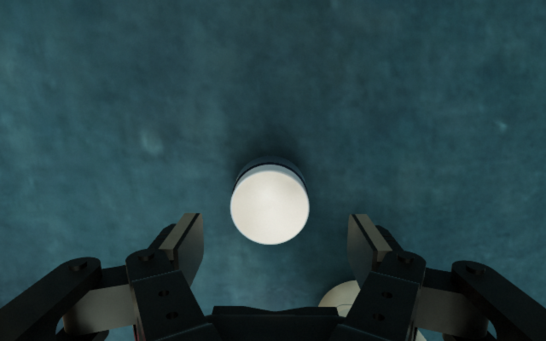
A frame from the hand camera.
Distance of the short cylinder at 253,164 from the lens? Give it in metres. Tell me briefly.

0.186 meters.

Calculate the distance from the point at 119,238 to the short cylinder at 253,164. Give it in metres. Tell me briefly.

I get 0.100 meters.

Next: depth of the point at 174,217 minus depth of the point at 119,298. Give it in metres. Tell me briefly.

0.109 meters more distance.

Where along the depth axis is the point at 119,238, counting from the camera? Give it in metres. Tell me briefly.

Maybe 0.214 meters.

distance from camera to the point at 381,280? Give it in metres. Tell me briefly.

I'd estimate 0.087 meters.

Report the depth value at the point at 322,11. Give it in metres. Tell me briefly.

I'd say 0.182 meters.

Find the depth of the point at 361,251. Give it in metres. Tell me briefly.

It's 0.130 meters away.

From where this photo was taken, how far away is the point at 383,37? Give it in metres. Tell me briefly.

Around 0.185 meters.

